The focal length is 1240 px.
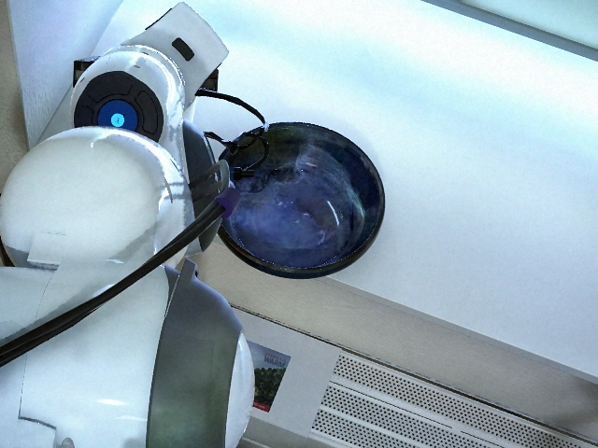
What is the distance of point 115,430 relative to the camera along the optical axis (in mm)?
607

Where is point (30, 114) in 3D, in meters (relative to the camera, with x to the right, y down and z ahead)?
(-0.282, -0.115, 1.300)

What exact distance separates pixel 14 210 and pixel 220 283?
0.759m

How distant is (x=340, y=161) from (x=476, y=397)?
12.96 inches

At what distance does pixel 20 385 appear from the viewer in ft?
1.977

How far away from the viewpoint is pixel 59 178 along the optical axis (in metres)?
0.671

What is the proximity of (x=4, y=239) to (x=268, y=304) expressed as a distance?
0.760 meters

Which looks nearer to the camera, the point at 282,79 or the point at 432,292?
the point at 432,292

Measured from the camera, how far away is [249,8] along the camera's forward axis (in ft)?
4.864

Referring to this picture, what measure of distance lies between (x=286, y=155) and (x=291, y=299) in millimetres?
173

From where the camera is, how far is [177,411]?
60.5 centimetres

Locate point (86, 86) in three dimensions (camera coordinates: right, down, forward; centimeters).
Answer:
(-16.3, -10.5, 94.7)

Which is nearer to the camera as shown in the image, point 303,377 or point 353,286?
point 353,286

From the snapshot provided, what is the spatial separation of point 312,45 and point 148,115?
1.814 feet

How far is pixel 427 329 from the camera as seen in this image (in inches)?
53.25

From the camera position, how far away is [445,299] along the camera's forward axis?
1.302 meters

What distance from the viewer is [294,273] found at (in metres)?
1.226

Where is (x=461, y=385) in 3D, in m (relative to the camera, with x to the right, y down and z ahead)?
(0.187, 0.187, 1.429)

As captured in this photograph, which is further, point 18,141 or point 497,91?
point 497,91

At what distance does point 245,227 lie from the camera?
4.291ft

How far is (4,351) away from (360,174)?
762 mm
